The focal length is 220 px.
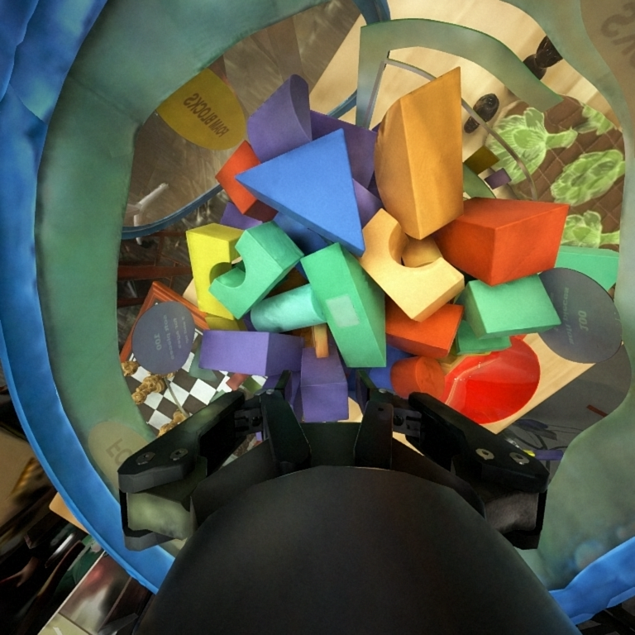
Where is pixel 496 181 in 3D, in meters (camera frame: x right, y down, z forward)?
(0.124, -0.094, 0.150)

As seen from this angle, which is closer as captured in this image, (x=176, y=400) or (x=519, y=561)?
(x=519, y=561)

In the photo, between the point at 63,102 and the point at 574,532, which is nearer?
the point at 63,102

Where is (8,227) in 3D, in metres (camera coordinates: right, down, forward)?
(-0.125, -0.036, 0.088)

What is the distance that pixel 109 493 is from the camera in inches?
4.39

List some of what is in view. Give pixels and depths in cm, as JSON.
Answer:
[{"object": "light orange foam arch", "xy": [381, 262], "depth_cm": 15.3}, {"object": "orange foam block", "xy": [407, 138], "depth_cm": 11.4}, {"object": "red foam brick", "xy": [524, 242], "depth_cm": 12.0}, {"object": "purple foam block", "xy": [324, 384], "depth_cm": 17.2}, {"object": "green foam triangular block", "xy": [336, 285], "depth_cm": 16.1}, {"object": "blue foam triangular block", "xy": [312, 169], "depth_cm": 12.5}]

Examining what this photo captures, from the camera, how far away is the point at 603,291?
0.334ft

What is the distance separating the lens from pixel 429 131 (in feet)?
0.38

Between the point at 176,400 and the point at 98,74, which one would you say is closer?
the point at 98,74

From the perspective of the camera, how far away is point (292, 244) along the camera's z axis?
168 millimetres

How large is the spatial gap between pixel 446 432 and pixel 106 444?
0.593ft

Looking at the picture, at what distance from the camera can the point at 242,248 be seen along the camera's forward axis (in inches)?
5.86

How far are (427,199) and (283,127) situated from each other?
0.09 m

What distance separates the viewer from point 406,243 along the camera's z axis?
0.585 feet

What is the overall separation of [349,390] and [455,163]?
0.18m

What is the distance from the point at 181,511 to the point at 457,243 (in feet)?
0.65

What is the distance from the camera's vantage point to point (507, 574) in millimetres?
28

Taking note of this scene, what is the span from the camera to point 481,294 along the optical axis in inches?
5.46
